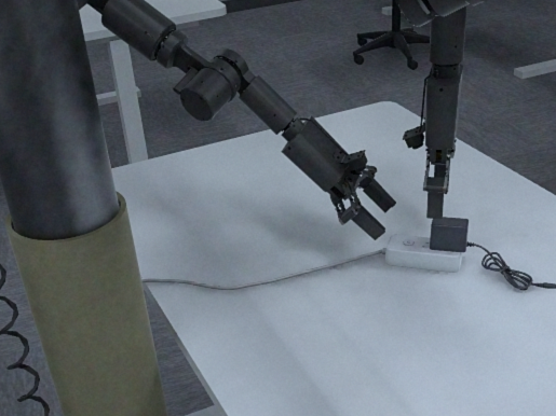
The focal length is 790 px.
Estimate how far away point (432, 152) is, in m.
1.135
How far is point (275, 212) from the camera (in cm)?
146.5
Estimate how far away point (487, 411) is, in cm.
100.4
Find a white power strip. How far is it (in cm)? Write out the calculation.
Location: (409, 250)
Edge pixels: (382, 248), (461, 257)
Size in pixels = √((461 − 382)² + (257 − 248)²) = 80 px
Real size ≈ 13.1 cm
Depth = focal length × real size / size in pixels = 790 × 13.1 / 80 = 129.4 cm
